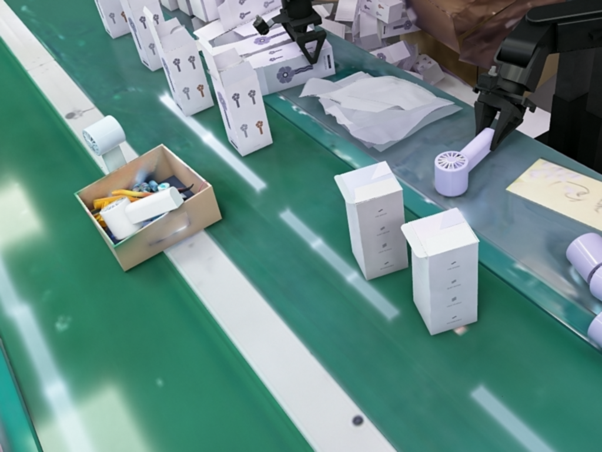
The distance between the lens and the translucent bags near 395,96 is 129 cm.
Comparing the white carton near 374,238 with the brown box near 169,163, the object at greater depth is the brown box.
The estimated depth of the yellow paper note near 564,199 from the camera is 109 cm.
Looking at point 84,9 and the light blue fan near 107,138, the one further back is point 84,9.
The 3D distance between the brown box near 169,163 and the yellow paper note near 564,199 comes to 73 cm.
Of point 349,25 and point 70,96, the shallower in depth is point 70,96.
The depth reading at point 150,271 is 113 cm.
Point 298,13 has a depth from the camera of 140 cm.
